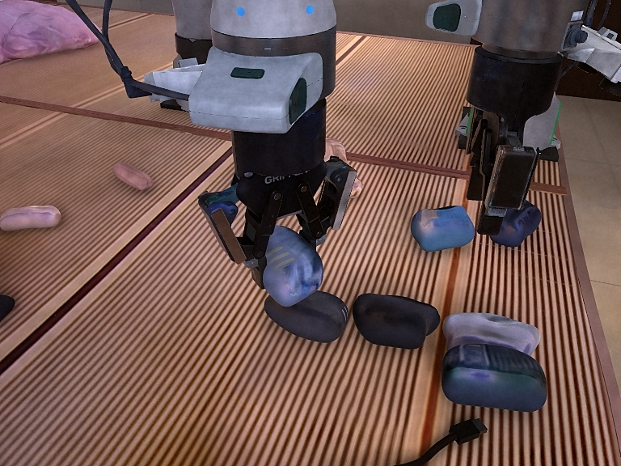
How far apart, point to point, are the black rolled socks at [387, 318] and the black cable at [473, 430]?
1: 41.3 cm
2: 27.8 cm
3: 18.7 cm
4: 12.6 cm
4: 12.6 cm
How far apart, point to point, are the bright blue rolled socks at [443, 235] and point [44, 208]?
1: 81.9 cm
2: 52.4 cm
2: 52.4 cm
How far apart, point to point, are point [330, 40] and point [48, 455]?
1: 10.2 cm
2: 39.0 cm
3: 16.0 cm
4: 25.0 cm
2: 39.0 cm
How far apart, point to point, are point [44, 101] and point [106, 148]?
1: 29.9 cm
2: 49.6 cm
1: 29.9 cm
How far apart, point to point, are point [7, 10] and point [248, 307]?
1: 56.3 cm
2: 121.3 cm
2: 121.3 cm
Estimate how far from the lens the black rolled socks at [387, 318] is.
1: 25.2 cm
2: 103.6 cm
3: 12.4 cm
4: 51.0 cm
4: 51.0 cm
